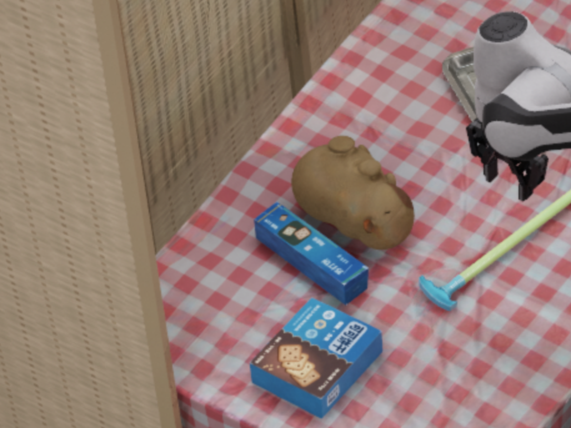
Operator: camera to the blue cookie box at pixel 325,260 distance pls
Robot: 448 centimetres
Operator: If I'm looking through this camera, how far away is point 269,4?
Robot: 517 centimetres
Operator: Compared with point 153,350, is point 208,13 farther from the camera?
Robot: Yes
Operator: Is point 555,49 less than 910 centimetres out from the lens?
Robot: Yes
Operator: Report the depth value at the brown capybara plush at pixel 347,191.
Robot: 449 centimetres
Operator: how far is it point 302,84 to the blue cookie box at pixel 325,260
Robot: 97 centimetres
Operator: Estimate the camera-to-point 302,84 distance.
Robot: 540 centimetres
